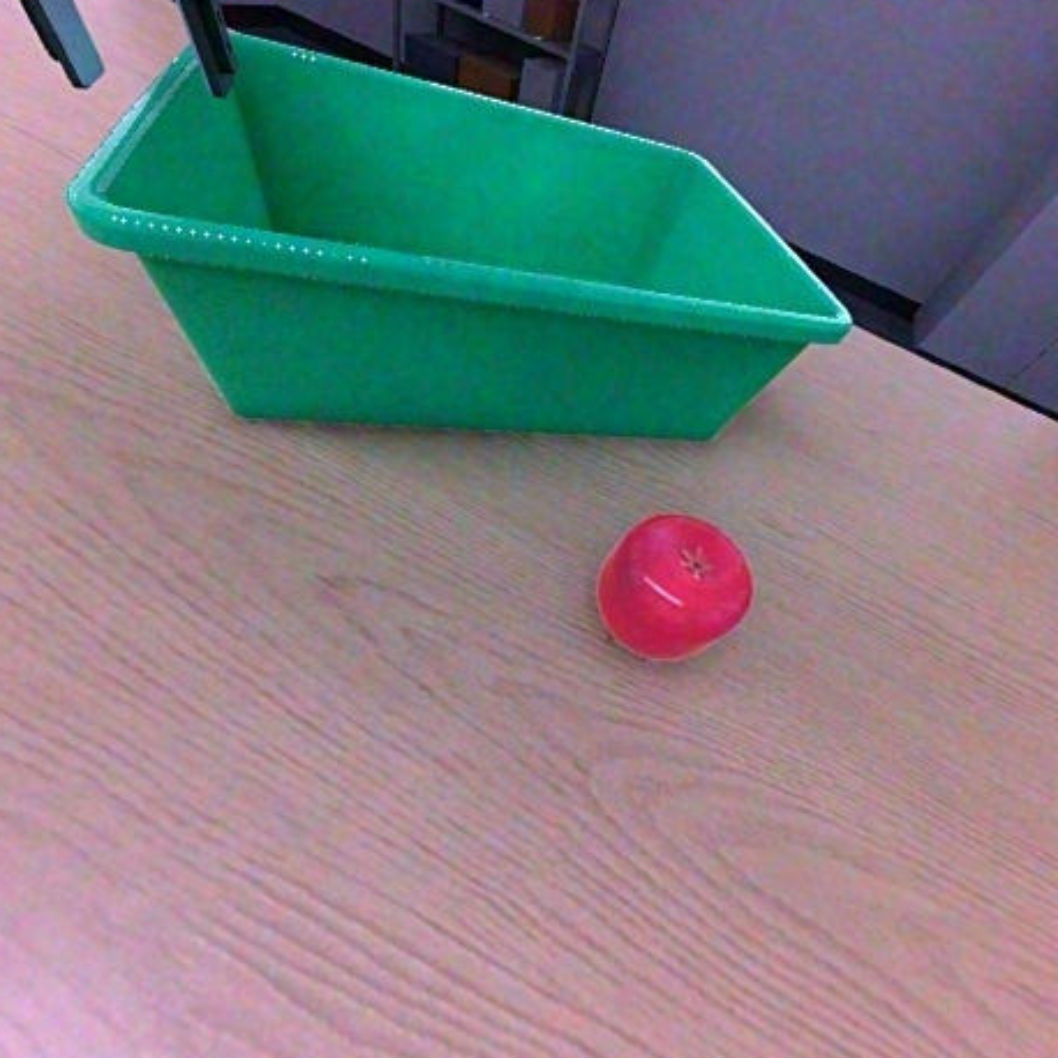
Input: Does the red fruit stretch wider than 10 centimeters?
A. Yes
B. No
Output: B
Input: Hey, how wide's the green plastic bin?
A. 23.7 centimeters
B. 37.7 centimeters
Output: B
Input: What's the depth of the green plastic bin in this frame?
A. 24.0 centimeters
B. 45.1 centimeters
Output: B
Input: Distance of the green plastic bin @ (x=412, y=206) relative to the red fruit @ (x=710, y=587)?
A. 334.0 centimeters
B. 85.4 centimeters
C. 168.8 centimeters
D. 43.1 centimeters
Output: D
